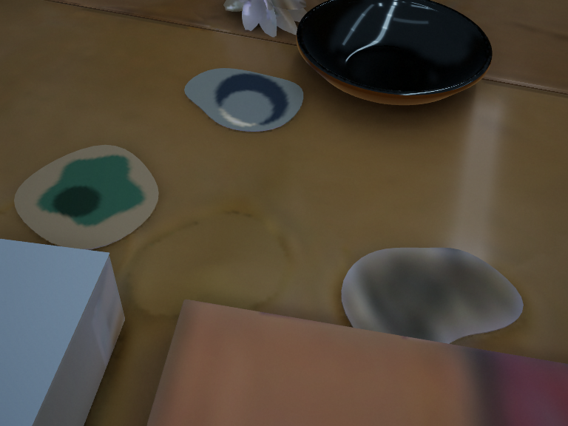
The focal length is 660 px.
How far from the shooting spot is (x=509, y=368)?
20.7cm

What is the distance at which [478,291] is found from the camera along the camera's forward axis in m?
0.253

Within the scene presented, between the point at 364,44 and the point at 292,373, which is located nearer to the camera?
the point at 292,373

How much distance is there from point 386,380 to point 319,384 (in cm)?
2.1

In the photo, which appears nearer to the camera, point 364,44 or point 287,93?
point 287,93

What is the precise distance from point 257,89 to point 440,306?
157 millimetres

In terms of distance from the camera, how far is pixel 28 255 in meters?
0.214

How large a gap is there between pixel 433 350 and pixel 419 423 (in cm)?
2.6

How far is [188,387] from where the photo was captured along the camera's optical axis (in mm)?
199

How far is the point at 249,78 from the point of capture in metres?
0.351

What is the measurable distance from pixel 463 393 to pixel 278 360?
5.7cm

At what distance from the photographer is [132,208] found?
11.04 inches

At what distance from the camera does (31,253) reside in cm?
21.4

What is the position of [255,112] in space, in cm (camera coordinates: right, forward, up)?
(-1.4, 33.0, 5.1)

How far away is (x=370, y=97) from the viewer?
31.4 cm

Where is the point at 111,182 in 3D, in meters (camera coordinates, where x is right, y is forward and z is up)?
(-0.077, 0.291, 0.014)
